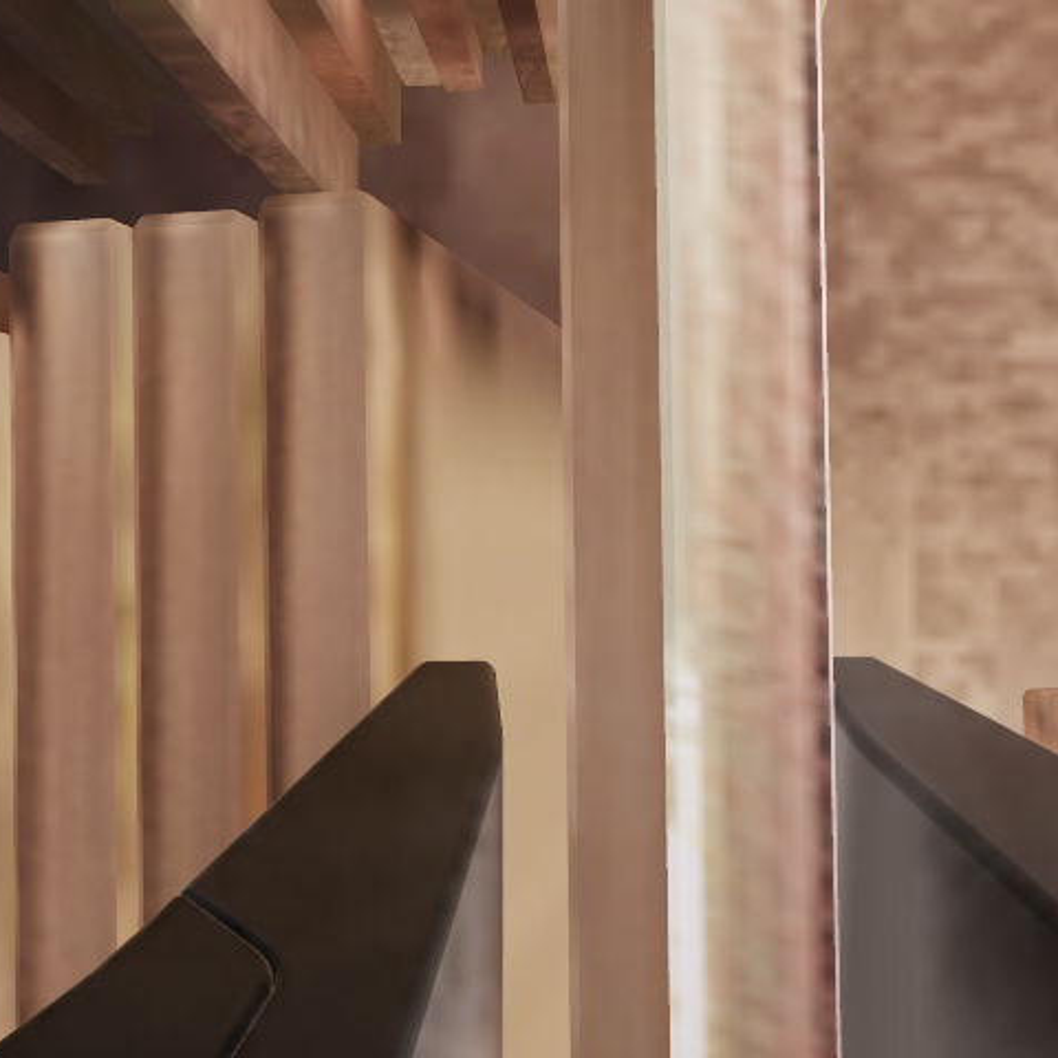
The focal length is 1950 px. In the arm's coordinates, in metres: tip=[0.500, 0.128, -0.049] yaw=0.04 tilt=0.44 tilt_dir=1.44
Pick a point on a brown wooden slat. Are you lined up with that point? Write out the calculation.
Brown wooden slat: pixel (51, 448)
Spot straight below the gripper: (597, 745)
Error right in the picture ≈ -0.033 m
Error up in the picture ≈ 0.018 m
Picture right, in the arm's axes = (cos(yaw), sin(yaw)) = (cos(0.04), sin(0.04)) = (0.999, 0.040)
Picture up, in the arm's axes = (-sin(yaw), cos(yaw)) = (-0.040, 0.999)
Move = error right × picture right + error up × picture up = -0.033 × (0.999, 0.040) + 0.018 × (-0.040, 0.999) = (-0.034, 0.017) m
New position = tip + move = (0.500, 0.128) + (-0.034, 0.017) = (0.466, 0.145) m
Distance to move = √((-0.034)² + 0.017²) = 0.038 m
Lined up (within 0.02 m)? 0.038 ≥ 0.02, so no
